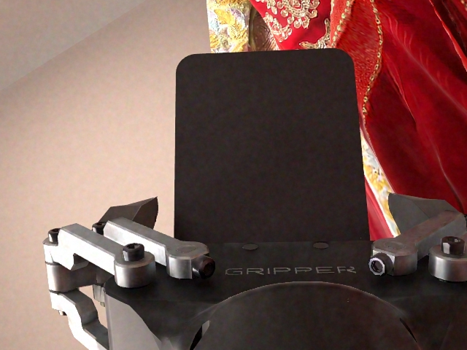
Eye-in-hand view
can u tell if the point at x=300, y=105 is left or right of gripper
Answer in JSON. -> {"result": "right"}
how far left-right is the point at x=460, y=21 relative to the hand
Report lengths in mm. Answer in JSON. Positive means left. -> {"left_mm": -232}
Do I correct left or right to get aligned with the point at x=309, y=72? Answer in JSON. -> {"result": "right"}
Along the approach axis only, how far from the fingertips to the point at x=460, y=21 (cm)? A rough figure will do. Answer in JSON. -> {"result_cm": 37}
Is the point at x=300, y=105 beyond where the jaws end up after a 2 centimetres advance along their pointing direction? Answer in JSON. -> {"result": false}
